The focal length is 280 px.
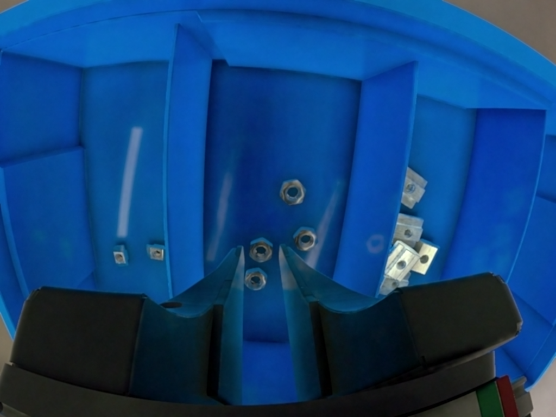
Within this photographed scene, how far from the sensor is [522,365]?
0.446 ft

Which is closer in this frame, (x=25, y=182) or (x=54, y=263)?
(x=25, y=182)

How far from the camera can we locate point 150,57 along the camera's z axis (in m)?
0.119

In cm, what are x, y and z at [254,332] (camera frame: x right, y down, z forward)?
(-1.6, 8.5, 17.8)

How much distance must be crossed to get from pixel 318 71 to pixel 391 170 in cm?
6.4

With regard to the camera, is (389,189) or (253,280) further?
(253,280)

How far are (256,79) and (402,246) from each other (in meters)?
0.121

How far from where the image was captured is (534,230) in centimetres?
15.1

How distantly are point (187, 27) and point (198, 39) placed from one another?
16mm

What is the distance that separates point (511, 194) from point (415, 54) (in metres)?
0.099

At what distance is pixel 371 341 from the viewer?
3.7 centimetres

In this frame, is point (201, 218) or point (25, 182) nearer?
point (25, 182)

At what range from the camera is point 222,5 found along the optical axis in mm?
63

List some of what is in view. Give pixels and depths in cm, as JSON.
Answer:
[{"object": "hex nut", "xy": [286, 185], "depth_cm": 14.4}, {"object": "small metal nut", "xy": [269, 244], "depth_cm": 15.3}, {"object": "square nut", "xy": [401, 256], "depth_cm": 14.6}, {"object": "silver ring shaped nut", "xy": [311, 245], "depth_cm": 15.5}]

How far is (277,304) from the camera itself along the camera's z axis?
17.2cm

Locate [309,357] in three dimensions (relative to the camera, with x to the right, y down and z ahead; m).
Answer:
(0.009, 0.042, 0.070)

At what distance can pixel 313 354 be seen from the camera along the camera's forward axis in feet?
0.216

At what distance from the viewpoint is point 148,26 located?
74 millimetres
